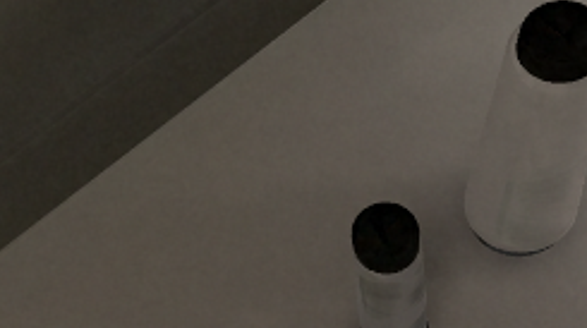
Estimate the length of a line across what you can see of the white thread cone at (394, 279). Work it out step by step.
Real size ≈ 3.7 cm
Edge pixels: (354, 283), (423, 277)
Size in the image = √((423 − 354)² + (283 − 277)²) = 69 px
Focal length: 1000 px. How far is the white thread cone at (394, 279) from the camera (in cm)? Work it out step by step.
Depth = focal length × real size / size in the image = 1000 × 3.7 / 69 = 53.6 cm
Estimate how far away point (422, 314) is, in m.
0.588
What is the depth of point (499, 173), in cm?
57.6
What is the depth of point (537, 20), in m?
0.506
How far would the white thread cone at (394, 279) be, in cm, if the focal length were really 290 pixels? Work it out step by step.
Depth = focal length × real size / size in the image = 290 × 3.7 / 69 = 15.6 cm
